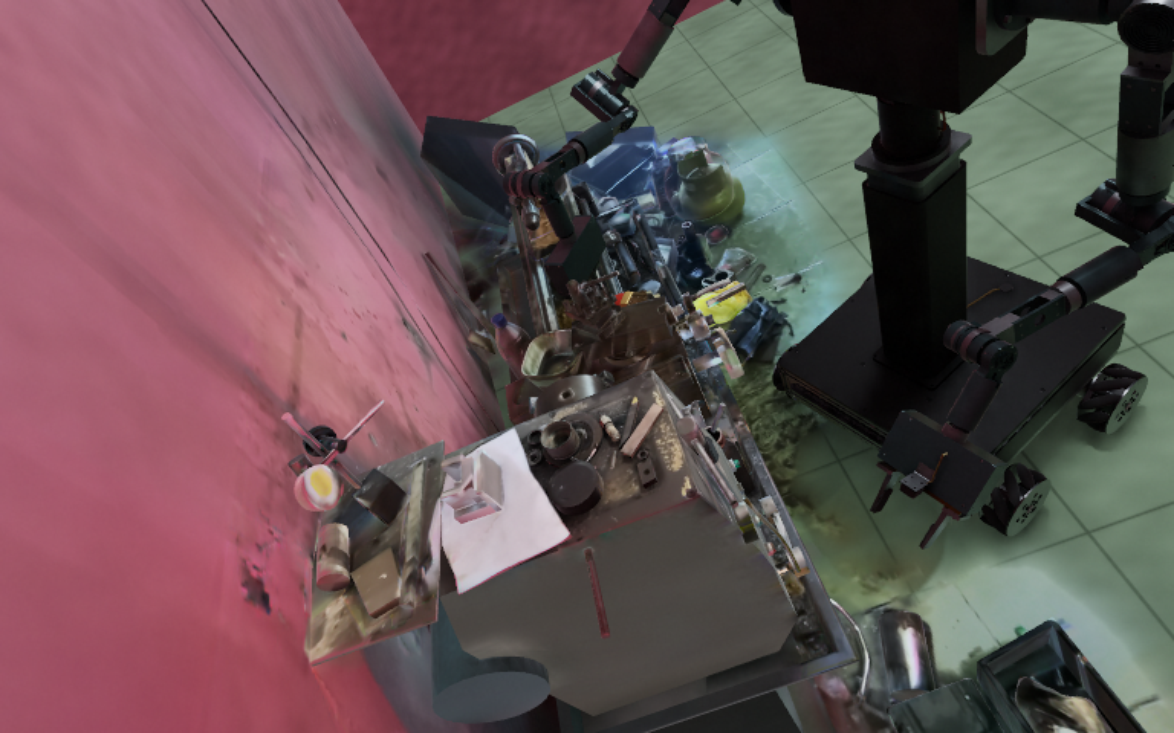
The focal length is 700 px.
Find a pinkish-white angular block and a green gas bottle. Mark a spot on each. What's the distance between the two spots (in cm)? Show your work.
Pinkish-white angular block: pixel (485, 481), depth ≈ 83.5 cm
Green gas bottle: pixel (705, 194), depth ≈ 270.8 cm
Offset in the image plane ≈ 98.5 cm
Depth offset = 270.8 − 83.5 = 187.3 cm
Distance = √(offset in the image plane² + depth offset²) = √(98.5² + 187.3²) = 211.6 cm
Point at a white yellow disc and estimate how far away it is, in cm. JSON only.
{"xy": [317, 492], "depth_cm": 80.1}
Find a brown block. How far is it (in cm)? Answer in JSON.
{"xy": [376, 594], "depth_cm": 86.1}
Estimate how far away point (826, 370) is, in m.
1.804
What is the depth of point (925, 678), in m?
1.451
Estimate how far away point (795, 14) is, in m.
1.211
